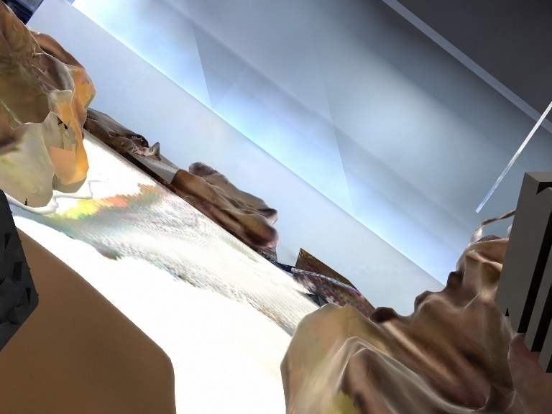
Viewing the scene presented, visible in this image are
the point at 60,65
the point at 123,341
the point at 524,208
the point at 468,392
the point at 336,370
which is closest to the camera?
the point at 524,208

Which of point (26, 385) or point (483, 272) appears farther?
point (483, 272)

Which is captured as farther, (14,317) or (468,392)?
(468,392)

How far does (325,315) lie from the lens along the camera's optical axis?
57.3 cm

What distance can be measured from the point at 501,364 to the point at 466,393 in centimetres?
6.9

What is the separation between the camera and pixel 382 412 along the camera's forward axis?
0.289m

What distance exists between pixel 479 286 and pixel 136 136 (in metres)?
1.438

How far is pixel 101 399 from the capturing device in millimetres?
207

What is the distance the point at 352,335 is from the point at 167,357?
0.272 m

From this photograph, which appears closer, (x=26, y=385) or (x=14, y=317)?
(x=14, y=317)

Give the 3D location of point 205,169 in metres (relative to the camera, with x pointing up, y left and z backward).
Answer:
(0.167, 0.310, -1.875)

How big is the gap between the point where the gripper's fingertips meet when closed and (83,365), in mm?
191

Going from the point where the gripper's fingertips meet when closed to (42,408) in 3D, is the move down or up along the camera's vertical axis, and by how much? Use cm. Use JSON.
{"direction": "down", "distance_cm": 7.8}

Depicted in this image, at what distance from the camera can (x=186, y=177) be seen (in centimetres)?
141.0

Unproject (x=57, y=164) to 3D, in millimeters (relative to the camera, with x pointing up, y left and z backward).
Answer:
(66, 338, -658)

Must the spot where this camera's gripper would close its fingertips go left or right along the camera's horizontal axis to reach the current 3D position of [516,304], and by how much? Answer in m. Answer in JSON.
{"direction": "right", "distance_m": 0.039}

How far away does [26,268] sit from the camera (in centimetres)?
7.0

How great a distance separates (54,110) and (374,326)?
1.840 ft

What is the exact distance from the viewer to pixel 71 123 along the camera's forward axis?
2.297ft

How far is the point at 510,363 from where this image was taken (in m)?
0.287

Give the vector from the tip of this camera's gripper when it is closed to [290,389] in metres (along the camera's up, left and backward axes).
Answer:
(-0.224, -0.020, -0.463)

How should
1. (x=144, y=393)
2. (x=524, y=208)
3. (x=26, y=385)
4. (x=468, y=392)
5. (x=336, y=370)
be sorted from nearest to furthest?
1. (x=524, y=208)
2. (x=26, y=385)
3. (x=144, y=393)
4. (x=336, y=370)
5. (x=468, y=392)

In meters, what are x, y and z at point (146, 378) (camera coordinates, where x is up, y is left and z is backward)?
(-0.101, 0.076, -0.251)

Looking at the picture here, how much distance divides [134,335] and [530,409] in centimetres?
27.2

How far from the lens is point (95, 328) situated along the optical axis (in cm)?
25.1

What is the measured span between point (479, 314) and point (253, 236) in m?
1.006

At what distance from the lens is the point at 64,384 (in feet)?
0.641
